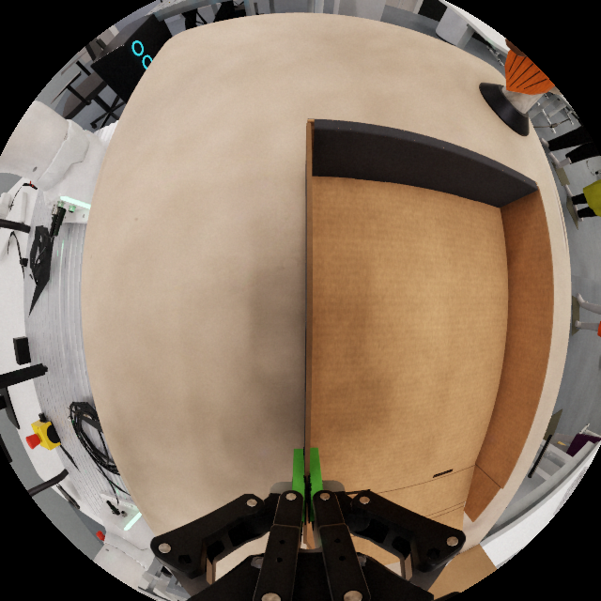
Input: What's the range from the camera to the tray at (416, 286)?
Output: 149 millimeters
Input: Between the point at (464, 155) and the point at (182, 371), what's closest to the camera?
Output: the point at (464, 155)
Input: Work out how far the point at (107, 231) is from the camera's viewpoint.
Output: 156 millimeters
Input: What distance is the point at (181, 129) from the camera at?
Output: 154 millimeters
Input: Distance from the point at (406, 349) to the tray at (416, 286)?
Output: 45 millimeters
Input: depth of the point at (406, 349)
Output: 150 millimeters
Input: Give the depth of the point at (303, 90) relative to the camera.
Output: 153 millimeters
